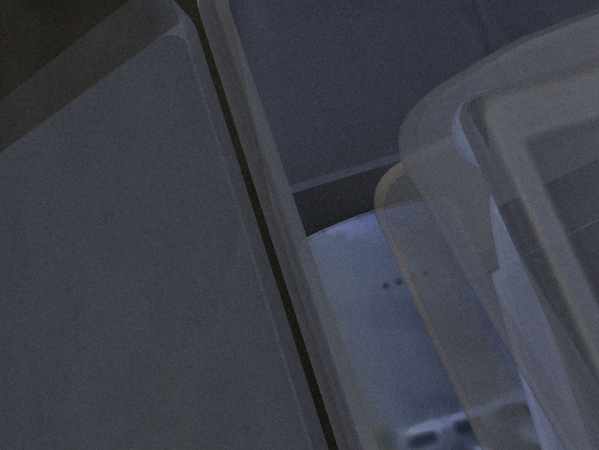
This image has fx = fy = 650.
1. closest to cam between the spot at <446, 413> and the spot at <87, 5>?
The spot at <446, 413> is closest.
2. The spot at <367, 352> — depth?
It's roughly 0.173 meters from the lens.
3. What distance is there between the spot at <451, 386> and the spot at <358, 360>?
Roughly 0.025 meters.
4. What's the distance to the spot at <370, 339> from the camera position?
0.174 meters or so.
